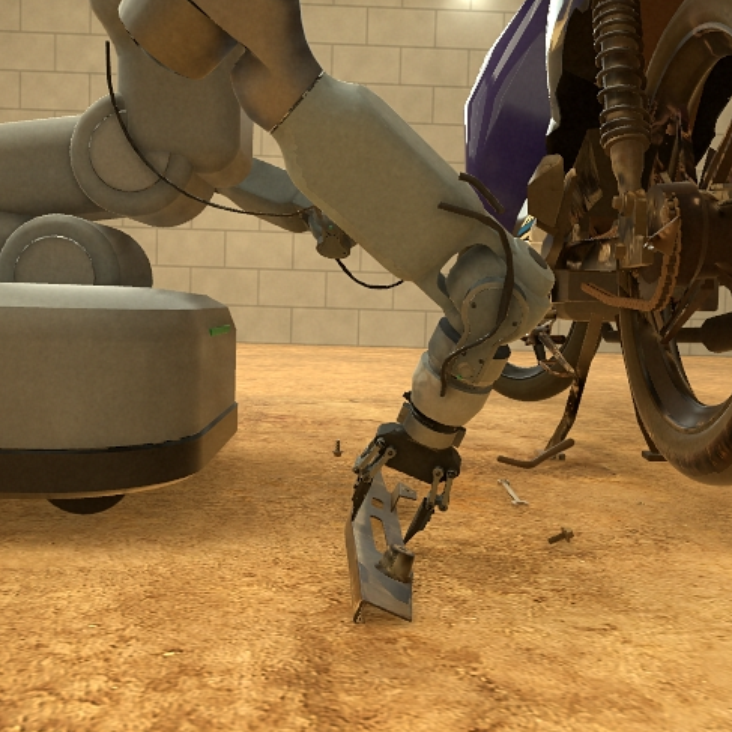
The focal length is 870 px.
The surface at (60,163) lies at roughly 1080mm from the camera.
Comparing how far the surface at (326,194) and the surface at (632,83) are from the camera, the nearer is the surface at (326,194).
The photo places the surface at (248,127) at a depth of 1177mm.
The camera sees the chain guard seen at (388,577) at a depth of 797mm.
Of the surface at (286,3) and the surface at (481,93), the more remote from the camera is the surface at (481,93).
Measured from the camera, the surface at (197,350) is 1023mm away.
The estimated distance from the chain guard seen at (388,577) to the surface at (286,3) is 497mm.
